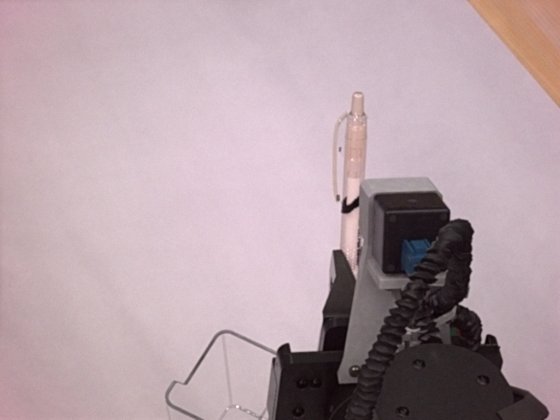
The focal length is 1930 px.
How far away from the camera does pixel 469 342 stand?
2.760 ft

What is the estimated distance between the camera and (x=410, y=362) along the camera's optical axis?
77.1cm

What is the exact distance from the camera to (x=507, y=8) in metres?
1.272

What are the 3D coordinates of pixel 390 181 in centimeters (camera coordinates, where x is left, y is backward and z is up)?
(-4.9, -84.8, 1.3)

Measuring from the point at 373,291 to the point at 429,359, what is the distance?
0.079 meters

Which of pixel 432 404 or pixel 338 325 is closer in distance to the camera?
pixel 432 404

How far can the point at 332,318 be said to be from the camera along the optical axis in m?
0.877

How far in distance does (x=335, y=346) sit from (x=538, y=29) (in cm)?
44.5

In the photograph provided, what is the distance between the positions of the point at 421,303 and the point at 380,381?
0.275 feet

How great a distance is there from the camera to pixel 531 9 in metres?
1.271

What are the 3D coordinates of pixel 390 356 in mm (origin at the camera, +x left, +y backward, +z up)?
(-41, -717, -54)

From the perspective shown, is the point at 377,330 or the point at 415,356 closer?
the point at 415,356

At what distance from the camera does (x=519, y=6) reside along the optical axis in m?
1.273

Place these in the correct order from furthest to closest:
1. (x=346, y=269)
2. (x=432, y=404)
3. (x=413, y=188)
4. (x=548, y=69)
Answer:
(x=548, y=69)
(x=346, y=269)
(x=413, y=188)
(x=432, y=404)

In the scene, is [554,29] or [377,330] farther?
[554,29]

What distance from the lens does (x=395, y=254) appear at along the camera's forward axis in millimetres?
817

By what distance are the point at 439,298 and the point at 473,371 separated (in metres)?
0.043

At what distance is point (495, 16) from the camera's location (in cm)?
126.9

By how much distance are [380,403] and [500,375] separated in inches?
2.01

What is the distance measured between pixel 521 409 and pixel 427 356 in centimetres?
4.4

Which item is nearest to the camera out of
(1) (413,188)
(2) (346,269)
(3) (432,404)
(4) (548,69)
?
(3) (432,404)

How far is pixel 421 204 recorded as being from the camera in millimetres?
819

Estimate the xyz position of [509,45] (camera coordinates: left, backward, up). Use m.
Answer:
(-0.149, -1.255, 0.107)
